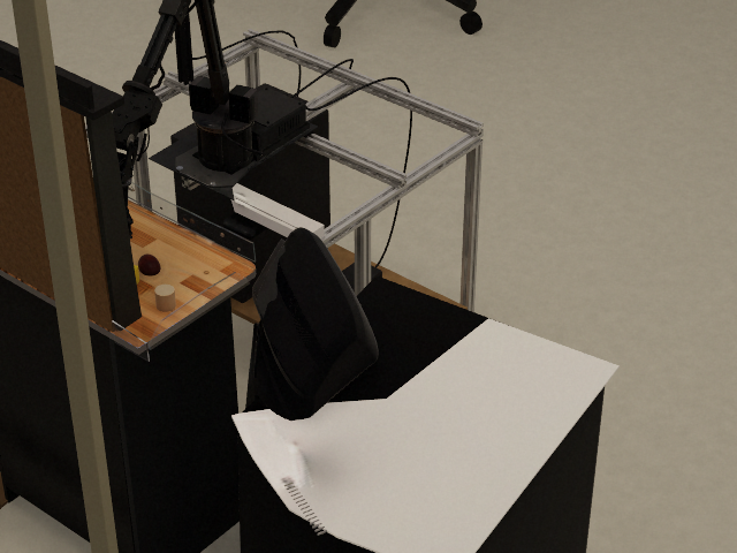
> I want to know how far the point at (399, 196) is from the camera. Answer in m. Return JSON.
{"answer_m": 2.63}
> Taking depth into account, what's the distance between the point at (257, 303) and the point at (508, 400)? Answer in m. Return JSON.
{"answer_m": 0.37}
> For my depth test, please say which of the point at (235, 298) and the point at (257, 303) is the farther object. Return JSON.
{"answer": "point at (235, 298)"}
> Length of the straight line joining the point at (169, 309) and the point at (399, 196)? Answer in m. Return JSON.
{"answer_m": 0.48}
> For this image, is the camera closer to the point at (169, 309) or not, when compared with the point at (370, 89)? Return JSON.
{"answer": true}
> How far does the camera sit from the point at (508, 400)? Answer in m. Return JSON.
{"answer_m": 2.26}
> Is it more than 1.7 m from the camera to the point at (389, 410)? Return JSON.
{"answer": true}
